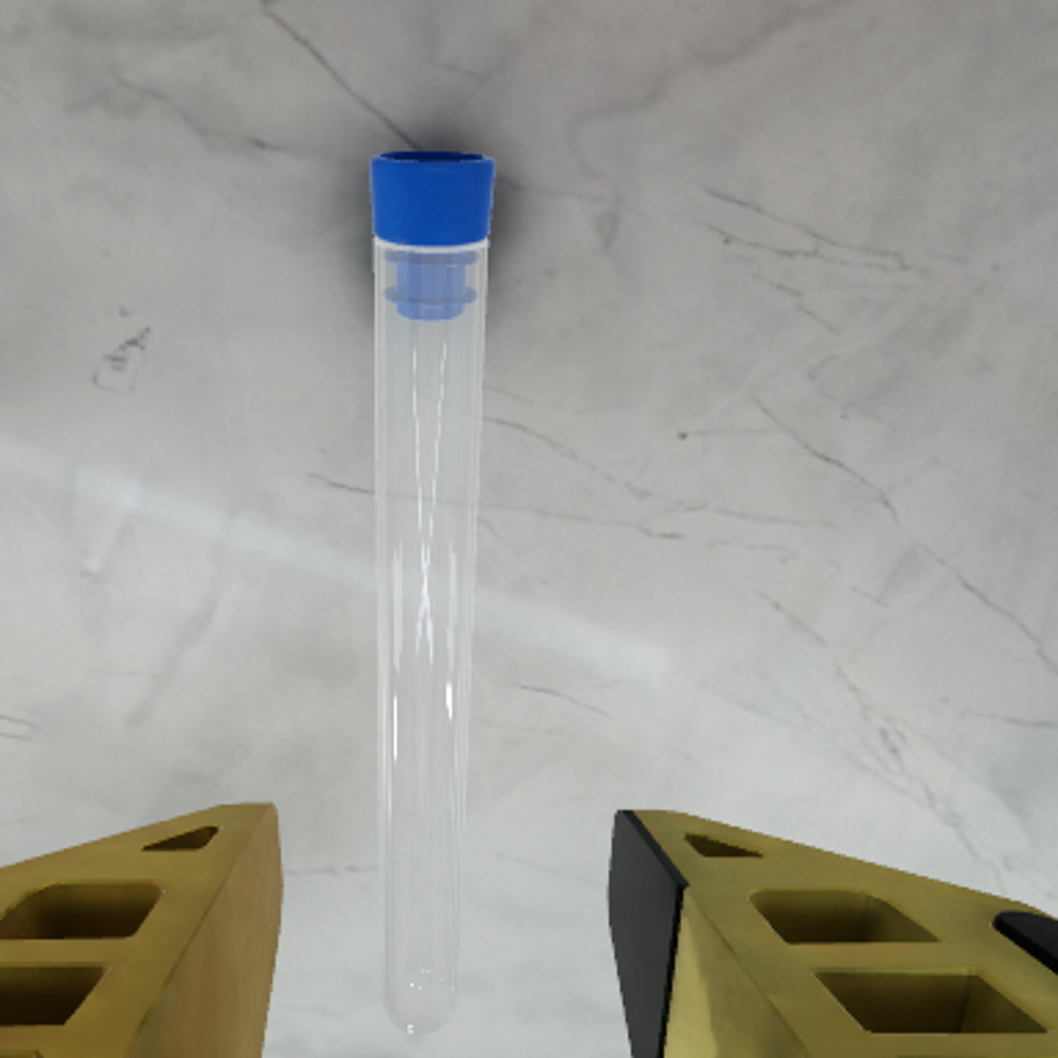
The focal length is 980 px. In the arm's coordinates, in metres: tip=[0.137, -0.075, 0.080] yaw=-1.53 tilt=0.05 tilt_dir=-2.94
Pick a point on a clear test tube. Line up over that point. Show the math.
Clear test tube: at (425, 444)
Where the gripper would land: (441, 602)
Offset right in the image: about -0.002 m
Offset up in the image: about 0.025 m
Image right, in the arm's axes = (cos(yaw), sin(yaw)) = (cos(-1.53), sin(-1.53)) = (0.041, -0.999)
Image up, in the arm's axes = (-sin(yaw), cos(yaw)) = (0.999, 0.041)
Move = offset right * image right + offset up * image up = -0.002 * (0.041, -0.999) + 0.025 * (0.999, 0.041) = (0.025, 0.003) m
Target = tip + move = (0.137, -0.075) + (0.025, 0.003) = (0.162, -0.072) m
Distance to move = sqrt(0.025^2 + 0.003^2) = 0.025 m
Lined up before moving (within 0.02 m)? 0.025 >= 0.02, so no
